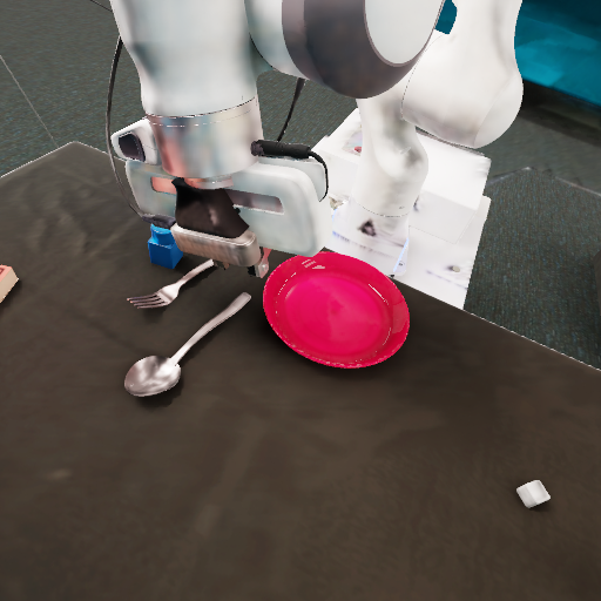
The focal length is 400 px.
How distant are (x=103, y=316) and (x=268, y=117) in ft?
6.14

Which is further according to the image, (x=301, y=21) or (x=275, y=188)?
(x=275, y=188)

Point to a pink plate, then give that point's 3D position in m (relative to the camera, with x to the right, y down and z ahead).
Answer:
(297, 295), at (-0.004, -0.007, 0.517)

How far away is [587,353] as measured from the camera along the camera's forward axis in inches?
51.90

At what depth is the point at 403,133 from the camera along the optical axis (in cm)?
60.3

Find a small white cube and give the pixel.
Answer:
(535,494)

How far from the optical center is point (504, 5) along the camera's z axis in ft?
1.49

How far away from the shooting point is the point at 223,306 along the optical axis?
489 millimetres

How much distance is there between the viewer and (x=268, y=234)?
344 millimetres

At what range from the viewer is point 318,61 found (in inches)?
9.39

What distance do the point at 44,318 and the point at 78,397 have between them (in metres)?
0.11

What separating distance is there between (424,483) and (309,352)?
17.8 cm

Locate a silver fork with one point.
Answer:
(166, 297)

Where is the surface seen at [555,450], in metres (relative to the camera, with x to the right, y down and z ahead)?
(0.280, 0.164, 0.434)

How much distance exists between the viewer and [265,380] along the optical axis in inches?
17.01

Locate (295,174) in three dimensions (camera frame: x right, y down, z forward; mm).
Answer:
(-4, -96, 301)

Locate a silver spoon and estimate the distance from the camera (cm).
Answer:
(137, 380), 40.0 cm

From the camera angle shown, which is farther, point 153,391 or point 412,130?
point 412,130

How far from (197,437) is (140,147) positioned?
26.5cm

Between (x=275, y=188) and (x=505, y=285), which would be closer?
(x=275, y=188)

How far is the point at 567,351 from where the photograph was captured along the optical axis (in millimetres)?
1311
